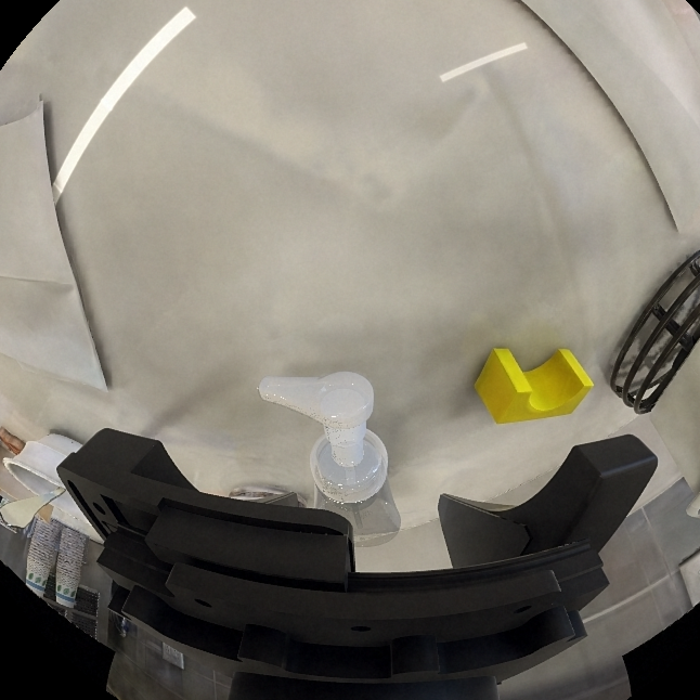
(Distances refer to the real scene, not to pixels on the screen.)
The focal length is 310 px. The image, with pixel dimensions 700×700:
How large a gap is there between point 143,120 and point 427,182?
0.11 metres

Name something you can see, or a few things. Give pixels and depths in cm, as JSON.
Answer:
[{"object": "paper sheet", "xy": [664, 138], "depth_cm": 6.7}, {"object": "yellow block", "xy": [538, 385], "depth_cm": 16.3}, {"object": "folded paper", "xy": [26, 281], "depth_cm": 9.9}, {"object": "black wire stand", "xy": [699, 279], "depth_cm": 10.5}]

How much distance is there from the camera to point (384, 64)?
68 millimetres

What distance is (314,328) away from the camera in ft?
0.46

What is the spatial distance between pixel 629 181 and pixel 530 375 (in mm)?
127

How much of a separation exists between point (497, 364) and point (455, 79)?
0.439ft

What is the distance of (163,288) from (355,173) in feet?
0.31

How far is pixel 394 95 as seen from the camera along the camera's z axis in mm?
76

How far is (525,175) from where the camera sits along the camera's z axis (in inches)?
3.69

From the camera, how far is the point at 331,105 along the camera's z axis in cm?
7.8

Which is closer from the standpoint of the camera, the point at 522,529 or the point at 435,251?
the point at 522,529

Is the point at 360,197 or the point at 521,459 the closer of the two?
the point at 360,197

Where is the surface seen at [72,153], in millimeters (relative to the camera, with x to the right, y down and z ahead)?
(-114, -74, 71)

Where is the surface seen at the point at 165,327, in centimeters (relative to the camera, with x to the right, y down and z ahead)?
(-9.0, -0.9, 13.3)

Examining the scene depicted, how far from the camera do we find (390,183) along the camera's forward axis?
97 millimetres

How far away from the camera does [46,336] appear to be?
124 mm

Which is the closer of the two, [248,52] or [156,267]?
[248,52]

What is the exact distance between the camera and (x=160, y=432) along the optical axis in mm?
193
